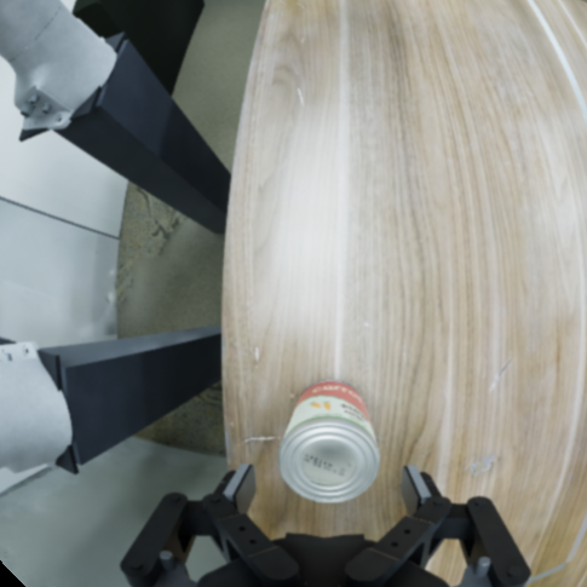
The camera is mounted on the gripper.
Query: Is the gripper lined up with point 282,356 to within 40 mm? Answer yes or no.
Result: no
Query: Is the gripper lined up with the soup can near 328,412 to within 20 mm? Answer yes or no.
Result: no
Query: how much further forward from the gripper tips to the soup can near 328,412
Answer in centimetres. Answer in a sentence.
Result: Depth-wise, along the approach, the soup can near 328,412 lies in front of the fingers by 2.6 cm.
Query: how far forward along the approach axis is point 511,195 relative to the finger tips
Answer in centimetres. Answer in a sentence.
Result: Depth-wise, along the approach, point 511,195 lies in front of the fingers by 11.3 cm.
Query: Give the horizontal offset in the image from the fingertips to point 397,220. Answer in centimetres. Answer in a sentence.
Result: Compared with the fingertips, point 397,220 sits off to the side by 6.3 cm right.
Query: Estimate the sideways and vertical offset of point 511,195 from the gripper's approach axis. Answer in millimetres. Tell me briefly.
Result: You'd move 194 mm right and 214 mm up.
